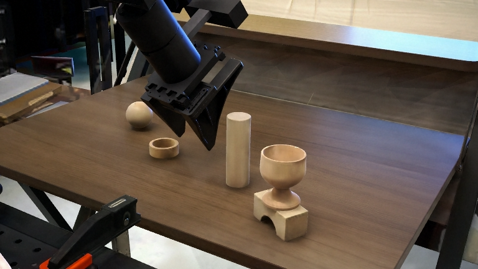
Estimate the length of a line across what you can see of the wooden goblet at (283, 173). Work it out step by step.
True span ≈ 7.1 cm
Opposite edges: (283, 144), (283, 211)
Apparent span = 211 − 144 = 67 px
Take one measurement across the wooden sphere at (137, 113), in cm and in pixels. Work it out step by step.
True span ≈ 4.1 cm
Opposite edges: (129, 105), (148, 124)
Apparent span = √((148 − 129)² + (124 − 105)²) = 27 px
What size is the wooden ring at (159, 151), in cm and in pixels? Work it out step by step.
True span ≈ 4.0 cm
Opposite edges: (149, 148), (178, 148)
Apparent span = 178 − 149 = 29 px
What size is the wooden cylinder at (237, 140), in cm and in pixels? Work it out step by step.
True span ≈ 9.4 cm
Opposite edges: (237, 187), (238, 112)
Apparent span = √((238 − 237)² + (187 − 112)²) = 75 px
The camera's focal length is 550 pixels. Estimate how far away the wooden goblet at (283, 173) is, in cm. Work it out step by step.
Depth = focal length × true span / apparent span = 550 × 7.1 / 67 = 58.3 cm
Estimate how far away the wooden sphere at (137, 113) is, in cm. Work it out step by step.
Depth = focal length × true span / apparent span = 550 × 4.1 / 27 = 83.5 cm
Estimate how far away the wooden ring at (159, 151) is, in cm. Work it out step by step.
Depth = focal length × true span / apparent span = 550 × 4.0 / 29 = 75.9 cm
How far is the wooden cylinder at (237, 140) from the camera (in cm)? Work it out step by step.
Depth = focal length × true span / apparent span = 550 × 9.4 / 75 = 68.9 cm
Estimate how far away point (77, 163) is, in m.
0.742
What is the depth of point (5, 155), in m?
0.763
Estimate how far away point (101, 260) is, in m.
0.500
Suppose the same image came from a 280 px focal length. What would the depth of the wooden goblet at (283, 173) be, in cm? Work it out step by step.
Depth = focal length × true span / apparent span = 280 × 7.1 / 67 = 29.7 cm
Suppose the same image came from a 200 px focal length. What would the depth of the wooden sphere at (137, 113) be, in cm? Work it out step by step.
Depth = focal length × true span / apparent span = 200 × 4.1 / 27 = 30.4 cm
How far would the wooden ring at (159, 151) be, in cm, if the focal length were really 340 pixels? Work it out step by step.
Depth = focal length × true span / apparent span = 340 × 4.0 / 29 = 46.9 cm
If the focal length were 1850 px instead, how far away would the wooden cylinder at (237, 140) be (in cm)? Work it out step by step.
Depth = focal length × true span / apparent span = 1850 × 9.4 / 75 = 231.9 cm
